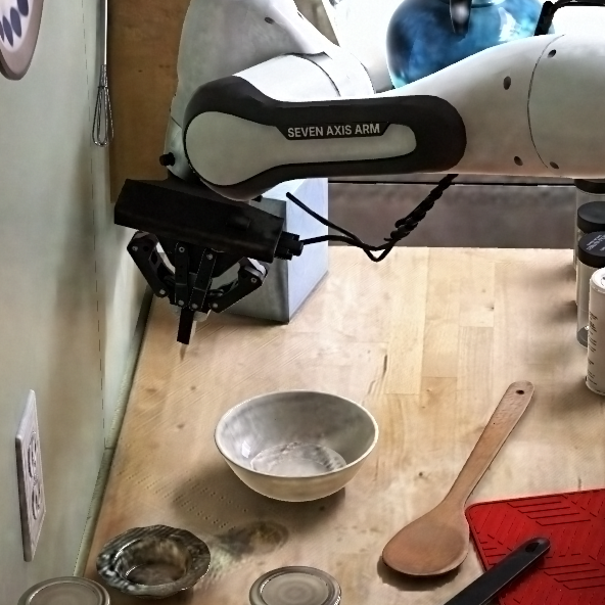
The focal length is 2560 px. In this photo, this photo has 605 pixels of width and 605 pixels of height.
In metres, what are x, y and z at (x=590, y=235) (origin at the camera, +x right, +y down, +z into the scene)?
(0.272, -0.063, 2.418)

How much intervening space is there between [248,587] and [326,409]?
0.740 ft

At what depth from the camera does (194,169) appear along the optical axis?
80.61 inches

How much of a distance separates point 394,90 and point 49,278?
30.4 centimetres

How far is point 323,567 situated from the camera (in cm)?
214.4

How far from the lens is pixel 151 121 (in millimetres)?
2267

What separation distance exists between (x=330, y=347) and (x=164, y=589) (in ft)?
1.438

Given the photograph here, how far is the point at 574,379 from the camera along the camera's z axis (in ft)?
7.863

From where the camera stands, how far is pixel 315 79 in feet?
6.776

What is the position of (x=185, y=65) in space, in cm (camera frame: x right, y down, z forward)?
(-9.8, -19.8, 213.4)

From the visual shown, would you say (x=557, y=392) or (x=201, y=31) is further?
(x=557, y=392)

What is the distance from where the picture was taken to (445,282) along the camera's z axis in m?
2.565

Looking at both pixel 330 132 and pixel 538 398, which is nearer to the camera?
pixel 330 132

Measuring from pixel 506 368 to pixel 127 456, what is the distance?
37.7cm

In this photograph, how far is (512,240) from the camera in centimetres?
285.7

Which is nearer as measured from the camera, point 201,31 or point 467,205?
point 201,31

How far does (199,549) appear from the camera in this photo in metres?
2.134
